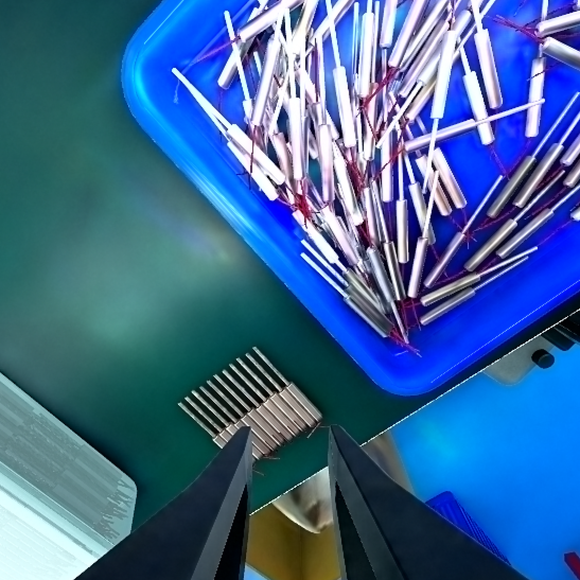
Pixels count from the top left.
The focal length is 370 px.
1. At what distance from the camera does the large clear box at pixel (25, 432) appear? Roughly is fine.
About 23 centimetres.
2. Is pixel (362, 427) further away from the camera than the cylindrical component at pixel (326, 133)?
Yes
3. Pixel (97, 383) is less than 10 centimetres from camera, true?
No
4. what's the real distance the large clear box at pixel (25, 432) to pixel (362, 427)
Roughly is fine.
I get 22 centimetres.
